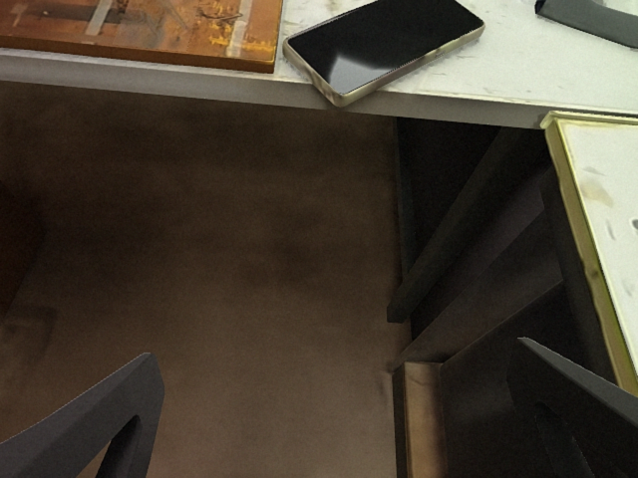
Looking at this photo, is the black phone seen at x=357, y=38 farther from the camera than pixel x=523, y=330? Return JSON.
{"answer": false}

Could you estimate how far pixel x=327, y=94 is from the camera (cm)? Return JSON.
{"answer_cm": 32.0}

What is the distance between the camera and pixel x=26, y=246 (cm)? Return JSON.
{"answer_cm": 100.0}

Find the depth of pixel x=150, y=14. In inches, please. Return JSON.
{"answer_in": 13.3}

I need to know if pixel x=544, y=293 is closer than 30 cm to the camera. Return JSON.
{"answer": false}

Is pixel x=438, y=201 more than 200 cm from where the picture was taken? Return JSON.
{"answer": false}

